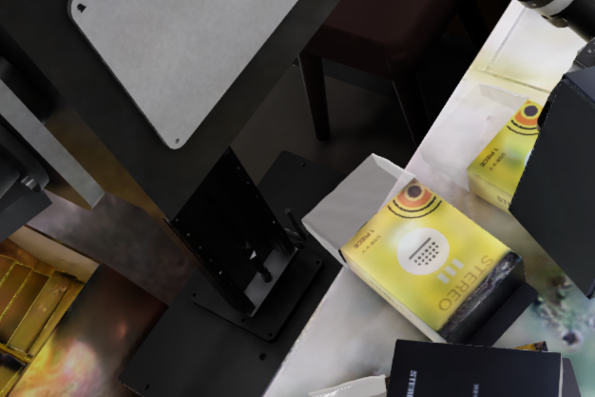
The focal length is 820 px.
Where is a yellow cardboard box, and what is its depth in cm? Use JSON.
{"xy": [455, 254], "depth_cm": 95.1}
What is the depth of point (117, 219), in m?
2.068
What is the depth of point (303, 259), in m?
1.441
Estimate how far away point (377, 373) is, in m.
0.949
